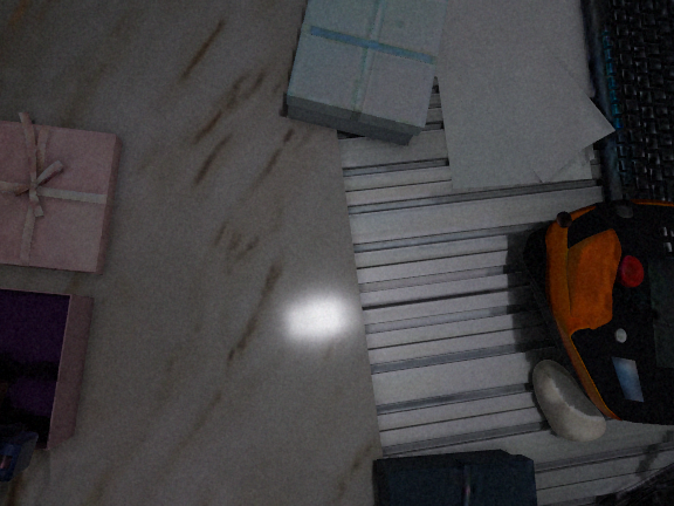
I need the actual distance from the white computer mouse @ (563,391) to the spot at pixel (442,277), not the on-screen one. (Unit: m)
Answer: 0.178m
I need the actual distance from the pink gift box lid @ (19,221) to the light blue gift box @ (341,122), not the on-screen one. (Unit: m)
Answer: 0.354m
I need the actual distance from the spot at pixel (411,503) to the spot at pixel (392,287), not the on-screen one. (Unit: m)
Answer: 0.230m
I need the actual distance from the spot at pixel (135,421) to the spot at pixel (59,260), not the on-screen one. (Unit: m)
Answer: 0.184m
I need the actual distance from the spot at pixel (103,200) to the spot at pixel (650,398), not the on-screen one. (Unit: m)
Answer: 0.580m
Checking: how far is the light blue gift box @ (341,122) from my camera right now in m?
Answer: 0.640m
